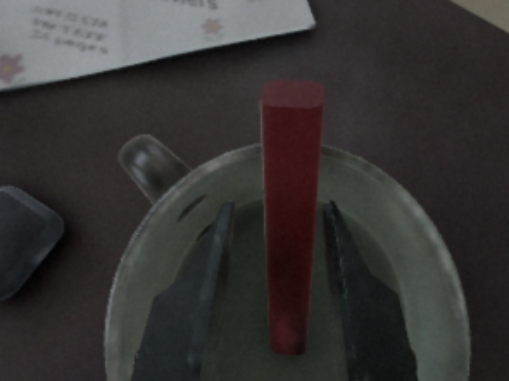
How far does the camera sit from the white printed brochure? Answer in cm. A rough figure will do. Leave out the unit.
26
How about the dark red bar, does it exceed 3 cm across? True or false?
false
